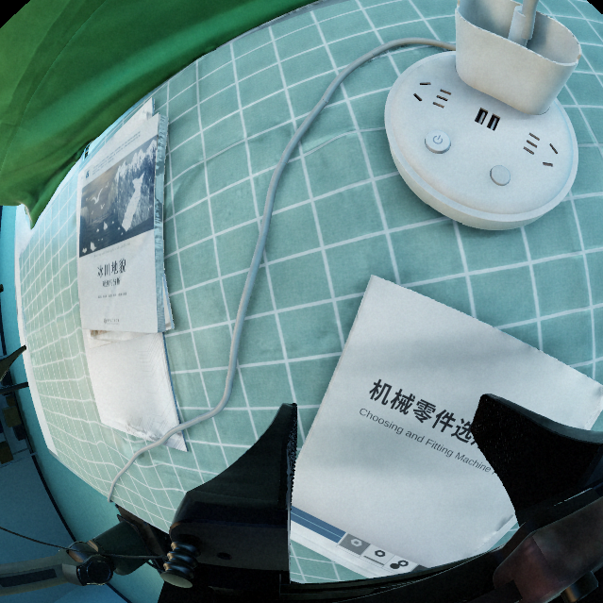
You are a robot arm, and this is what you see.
What's the depth to the white table lamp at (x=448, y=128)? Answer in cm. Digits only.
Answer:
14.2
how far away is the book at (x=125, y=226) from the camera in this shot
Answer in cm. Digits only.
Answer:
28.1
the depth at the power cord at (x=267, y=219)? Answer in cm. Digits only.
Answer:
22.3
Range to the spot at (x=528, y=309)? Answer in cm. Digits only.
Answer:
15.5
